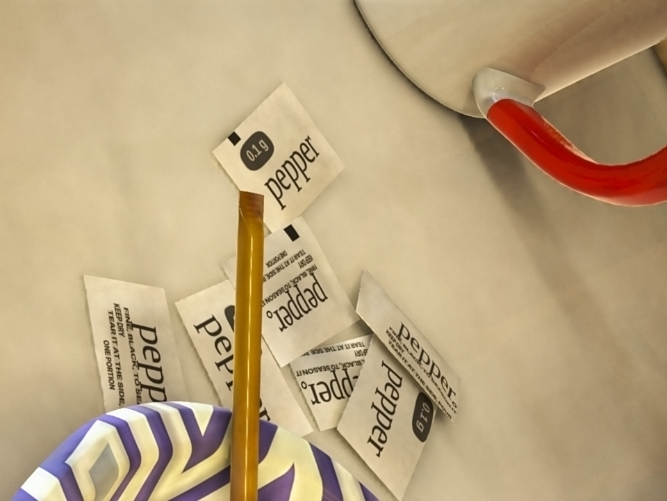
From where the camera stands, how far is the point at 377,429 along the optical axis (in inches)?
28.21

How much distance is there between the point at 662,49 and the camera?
875 mm

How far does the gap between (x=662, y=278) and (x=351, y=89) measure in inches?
4.59

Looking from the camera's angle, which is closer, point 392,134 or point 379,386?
point 379,386

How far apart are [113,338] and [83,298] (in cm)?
1.0

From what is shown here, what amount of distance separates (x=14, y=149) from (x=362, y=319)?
0.10 m

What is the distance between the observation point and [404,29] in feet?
2.54

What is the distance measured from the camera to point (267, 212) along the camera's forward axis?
0.72m

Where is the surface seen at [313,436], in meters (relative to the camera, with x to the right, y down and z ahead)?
(-0.004, 0.041, 0.705)

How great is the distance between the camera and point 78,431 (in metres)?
0.60

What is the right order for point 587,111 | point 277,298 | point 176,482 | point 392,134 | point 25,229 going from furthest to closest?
point 587,111 → point 392,134 → point 277,298 → point 25,229 → point 176,482

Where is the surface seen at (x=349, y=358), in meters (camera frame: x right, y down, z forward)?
(0.004, 0.024, 0.722)

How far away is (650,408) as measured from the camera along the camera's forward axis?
0.81 m

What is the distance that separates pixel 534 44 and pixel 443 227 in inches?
1.94

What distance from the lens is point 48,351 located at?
65.3 centimetres

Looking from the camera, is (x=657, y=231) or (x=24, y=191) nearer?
(x=24, y=191)

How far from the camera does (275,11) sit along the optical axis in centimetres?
75.6
